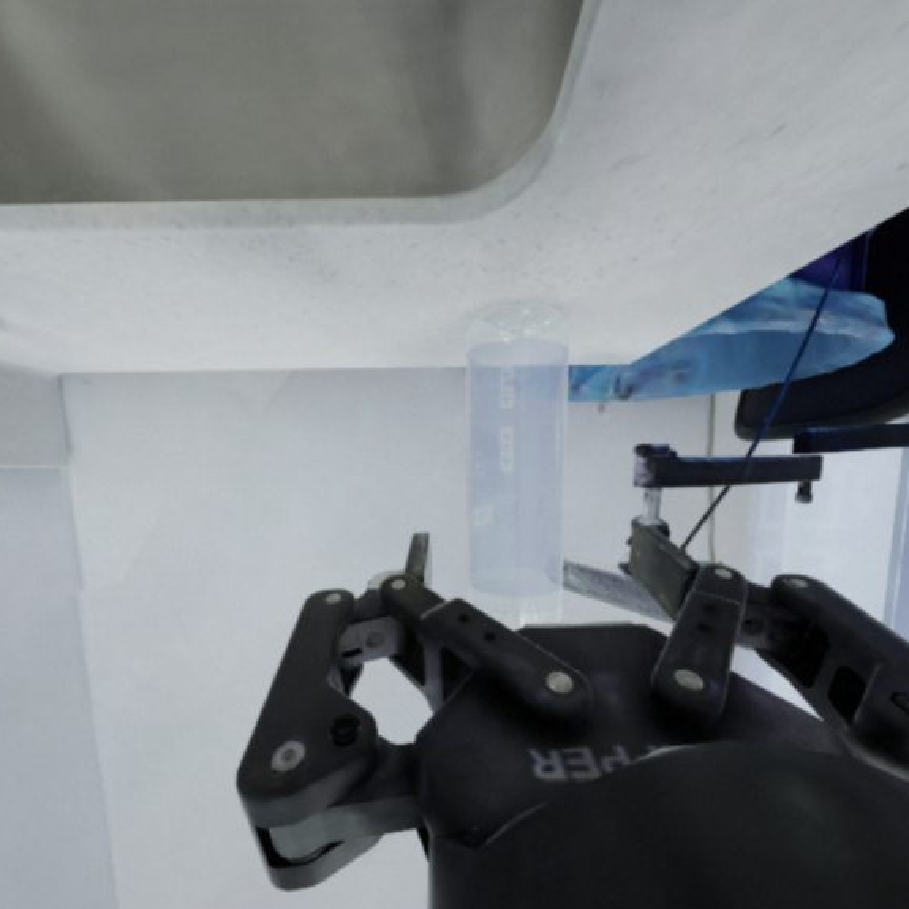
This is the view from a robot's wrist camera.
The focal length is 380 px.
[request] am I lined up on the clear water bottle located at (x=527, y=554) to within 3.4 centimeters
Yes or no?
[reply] No.
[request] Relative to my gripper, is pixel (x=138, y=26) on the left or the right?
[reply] Left.
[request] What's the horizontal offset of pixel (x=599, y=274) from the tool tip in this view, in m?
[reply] Right by 0.047 meters.
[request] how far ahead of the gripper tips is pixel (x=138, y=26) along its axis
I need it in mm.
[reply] 65 millimeters.
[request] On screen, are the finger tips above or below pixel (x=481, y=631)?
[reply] Above.
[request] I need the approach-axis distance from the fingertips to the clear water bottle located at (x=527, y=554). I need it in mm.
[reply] 65 millimeters.
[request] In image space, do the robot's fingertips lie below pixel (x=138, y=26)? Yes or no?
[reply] Yes.
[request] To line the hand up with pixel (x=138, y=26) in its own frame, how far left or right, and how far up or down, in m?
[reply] Left by 0.162 meters, up by 0.204 meters.
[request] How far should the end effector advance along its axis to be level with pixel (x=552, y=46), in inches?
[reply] 1.1 inches.
